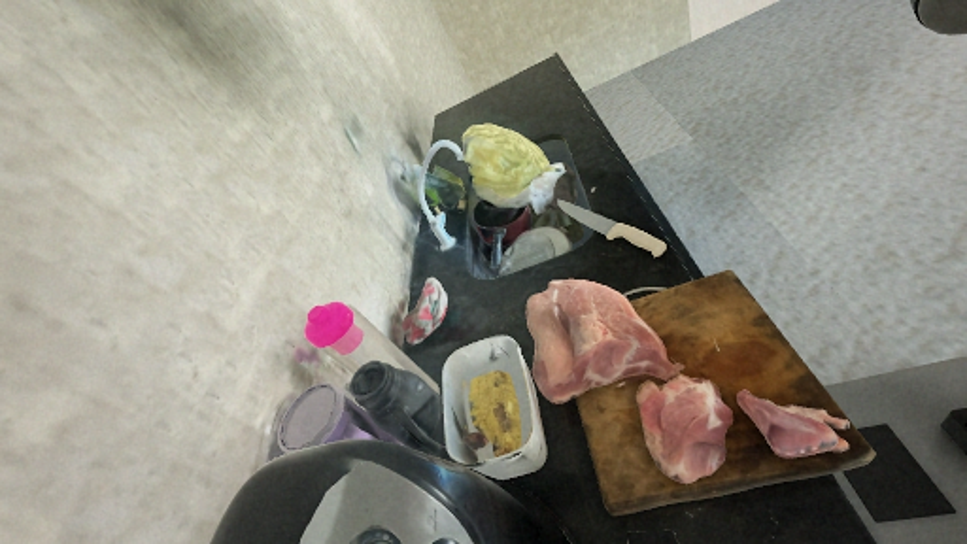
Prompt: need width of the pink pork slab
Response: 10.9 centimeters

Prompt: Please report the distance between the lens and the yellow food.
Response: 57.2 centimeters

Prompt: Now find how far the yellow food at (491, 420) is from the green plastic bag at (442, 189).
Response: 74.1 centimeters

